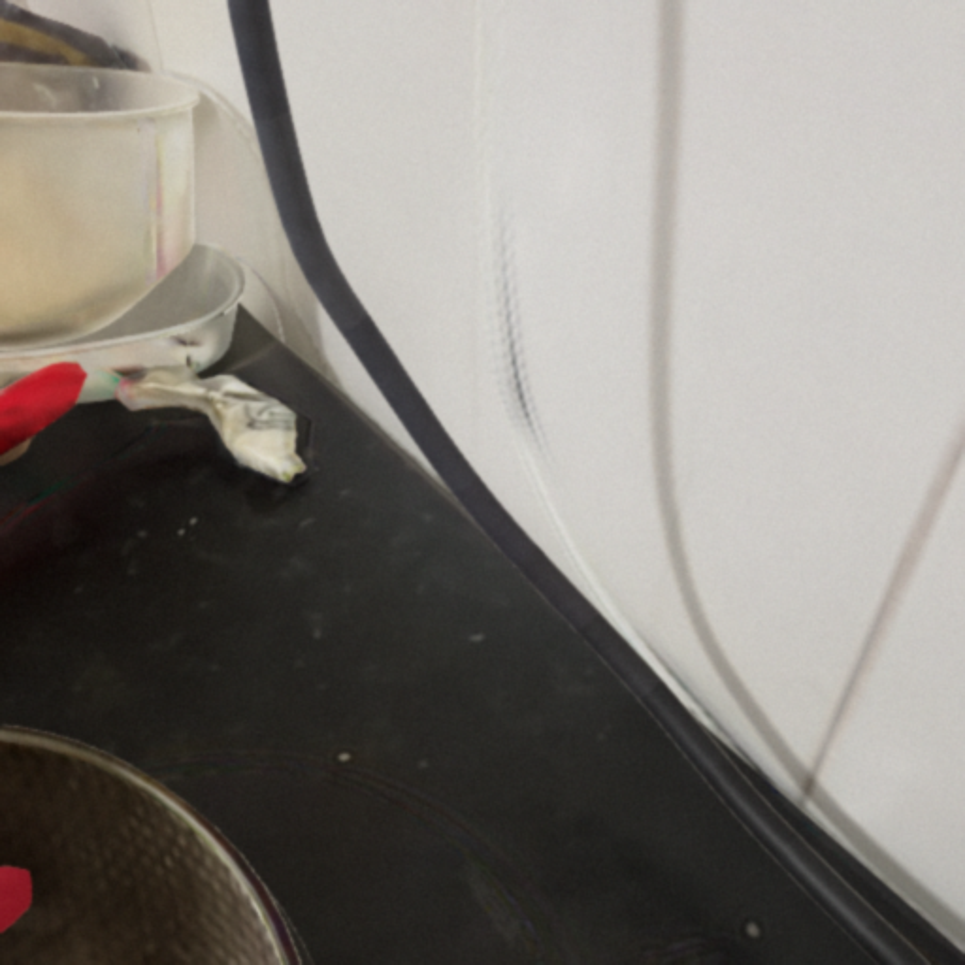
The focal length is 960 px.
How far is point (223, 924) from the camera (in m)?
0.26
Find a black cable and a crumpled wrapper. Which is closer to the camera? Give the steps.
Black cable: pixel (854, 911), depth ≈ 31.0 cm
Crumpled wrapper: pixel (264, 440), depth ≈ 55.5 cm
Depths: 31.0 < 55.5
Answer: black cable
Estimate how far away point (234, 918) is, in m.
0.26
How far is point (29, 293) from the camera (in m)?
0.55
